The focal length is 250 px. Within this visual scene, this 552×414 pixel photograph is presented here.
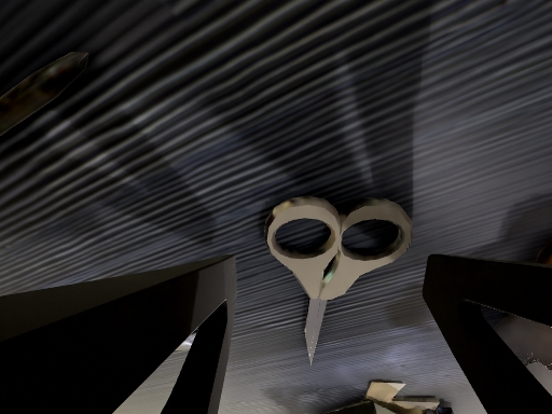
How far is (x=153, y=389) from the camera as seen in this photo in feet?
0.55

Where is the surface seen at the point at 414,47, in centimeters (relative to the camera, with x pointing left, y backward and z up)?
(-2.8, -5.1, 3.2)

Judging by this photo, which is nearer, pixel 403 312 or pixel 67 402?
pixel 67 402

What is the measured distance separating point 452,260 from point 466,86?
4.1 centimetres

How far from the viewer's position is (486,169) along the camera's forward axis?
6.8 cm

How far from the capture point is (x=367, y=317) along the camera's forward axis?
0.11 metres

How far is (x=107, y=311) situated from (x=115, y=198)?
6.3cm

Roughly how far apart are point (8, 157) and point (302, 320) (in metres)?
0.11

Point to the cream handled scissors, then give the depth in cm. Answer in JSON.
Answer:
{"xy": [345, 274], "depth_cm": 8.8}

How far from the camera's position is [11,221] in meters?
0.08

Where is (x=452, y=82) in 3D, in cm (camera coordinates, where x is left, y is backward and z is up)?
(-3.8, -5.5, 2.7)

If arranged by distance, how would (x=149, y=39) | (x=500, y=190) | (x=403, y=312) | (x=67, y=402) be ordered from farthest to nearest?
1. (x=403, y=312)
2. (x=500, y=190)
3. (x=149, y=39)
4. (x=67, y=402)

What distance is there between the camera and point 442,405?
0.605 ft

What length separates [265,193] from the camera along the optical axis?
73 millimetres

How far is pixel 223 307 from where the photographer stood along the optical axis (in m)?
0.06

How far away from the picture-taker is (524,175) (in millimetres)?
68

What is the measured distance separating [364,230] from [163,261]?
7.0cm

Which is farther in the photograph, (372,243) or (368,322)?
(368,322)
